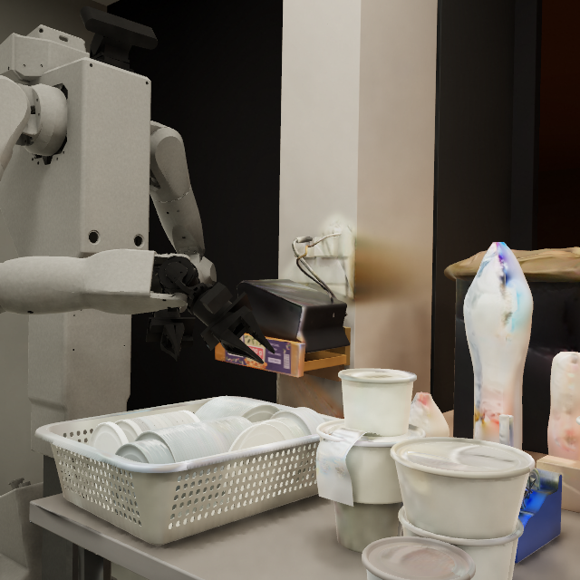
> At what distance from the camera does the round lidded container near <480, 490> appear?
2.2 feet
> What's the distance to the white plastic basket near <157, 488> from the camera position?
2.7 feet
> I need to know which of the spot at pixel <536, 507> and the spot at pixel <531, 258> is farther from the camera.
the spot at pixel <531, 258>
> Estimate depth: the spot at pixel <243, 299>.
3.5 feet
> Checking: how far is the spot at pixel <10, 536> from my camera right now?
5.4 feet
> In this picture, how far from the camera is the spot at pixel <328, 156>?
4.6 feet
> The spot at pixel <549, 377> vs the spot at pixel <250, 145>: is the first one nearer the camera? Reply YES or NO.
YES
